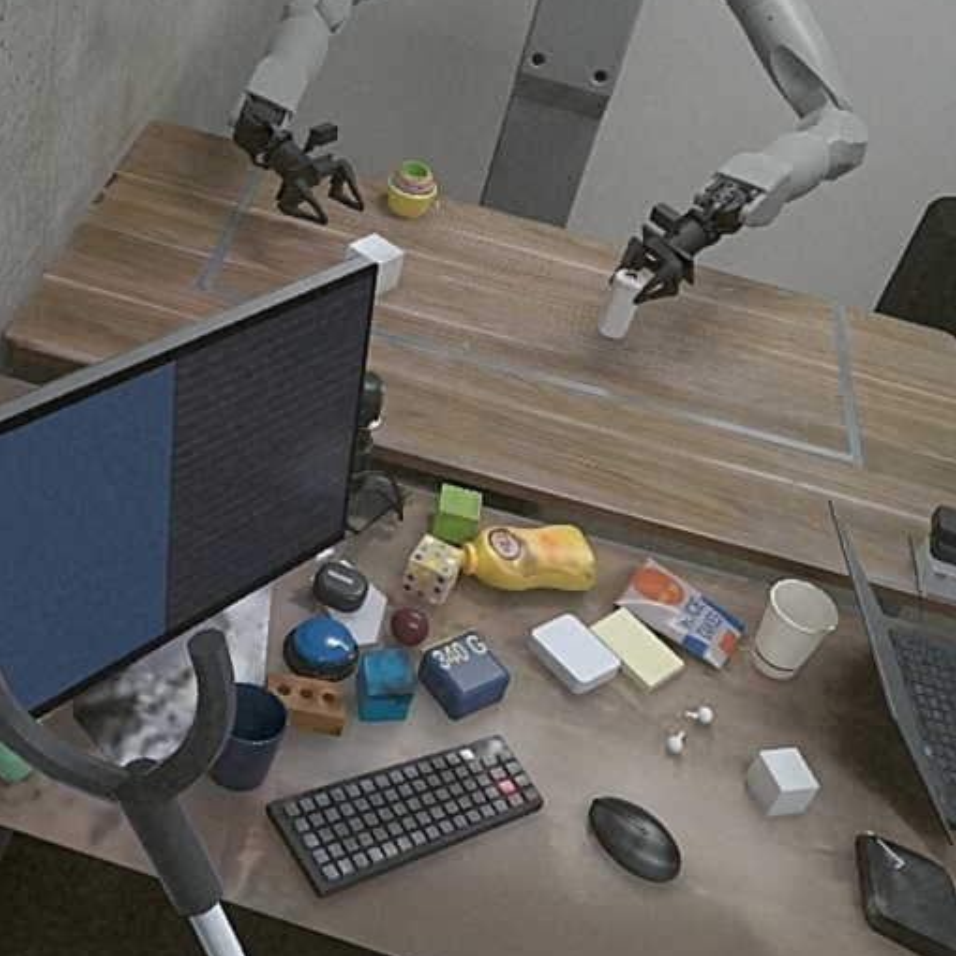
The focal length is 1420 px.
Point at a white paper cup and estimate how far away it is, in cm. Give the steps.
Pixel: (799, 617)
Edges: (781, 678), (811, 585)
Span in pixels = √((811 - 781)² + (678 - 585)²) = 98 px
True span ≈ 12.5 cm
Depth = focal length · true span / span in pixels = 1420 · 12.5 / 98 = 181.1 cm
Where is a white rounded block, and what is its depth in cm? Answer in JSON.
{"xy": [574, 658], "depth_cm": 174.2}
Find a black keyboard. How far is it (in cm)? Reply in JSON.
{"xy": [411, 805], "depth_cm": 153.2}
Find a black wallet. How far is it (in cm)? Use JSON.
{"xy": [923, 923], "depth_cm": 152.3}
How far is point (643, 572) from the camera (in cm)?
190.0
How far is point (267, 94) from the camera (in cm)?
233.8
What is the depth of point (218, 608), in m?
1.57
